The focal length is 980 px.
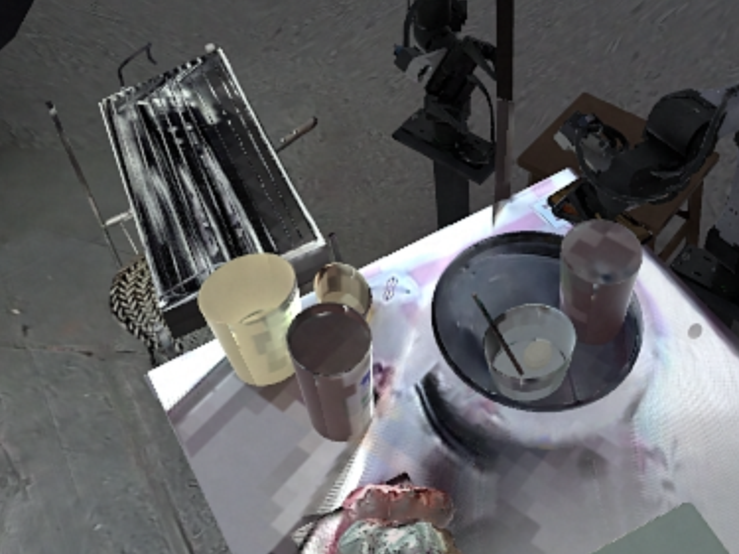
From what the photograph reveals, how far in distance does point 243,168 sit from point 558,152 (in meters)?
0.759

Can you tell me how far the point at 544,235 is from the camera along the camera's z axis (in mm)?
1335

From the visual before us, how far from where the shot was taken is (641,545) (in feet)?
2.703

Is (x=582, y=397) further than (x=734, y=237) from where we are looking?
No

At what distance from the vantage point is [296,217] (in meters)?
1.460

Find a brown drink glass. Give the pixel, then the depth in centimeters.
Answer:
(332,342), 111.9 centimeters

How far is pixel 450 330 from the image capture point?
1.267m

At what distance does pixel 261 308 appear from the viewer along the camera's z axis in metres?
1.267

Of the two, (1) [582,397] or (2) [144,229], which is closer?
(1) [582,397]

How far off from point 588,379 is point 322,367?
0.341 metres

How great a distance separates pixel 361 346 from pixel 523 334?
0.782 feet

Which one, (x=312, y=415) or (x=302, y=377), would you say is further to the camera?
(x=312, y=415)

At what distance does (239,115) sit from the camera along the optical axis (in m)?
1.574

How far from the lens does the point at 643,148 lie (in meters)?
1.190

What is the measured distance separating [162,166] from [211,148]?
0.262 ft

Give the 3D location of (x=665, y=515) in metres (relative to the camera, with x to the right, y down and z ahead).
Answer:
(0.256, 0.207, 0.839)

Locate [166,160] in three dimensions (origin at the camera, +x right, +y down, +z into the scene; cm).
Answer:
(-31.7, -18.3, 156.4)

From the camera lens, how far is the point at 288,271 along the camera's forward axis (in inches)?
47.07
